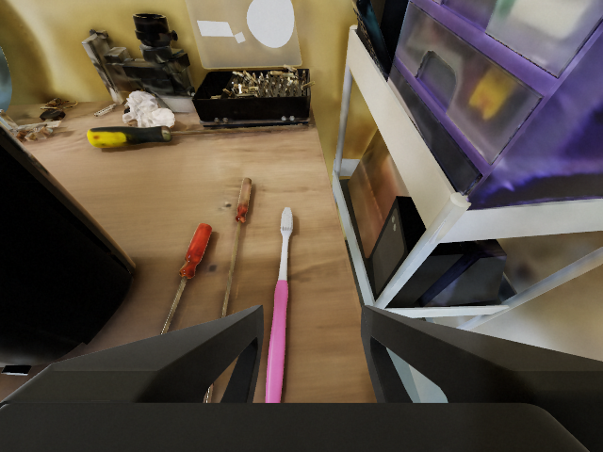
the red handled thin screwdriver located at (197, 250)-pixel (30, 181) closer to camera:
Pixel (30, 181)
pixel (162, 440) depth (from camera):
27 millimetres
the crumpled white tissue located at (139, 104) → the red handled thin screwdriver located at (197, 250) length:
279 millimetres
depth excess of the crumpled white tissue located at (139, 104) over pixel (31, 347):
206 millimetres
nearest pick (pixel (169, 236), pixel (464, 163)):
Pixel (464, 163)
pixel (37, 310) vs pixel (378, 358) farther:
Pixel (37, 310)
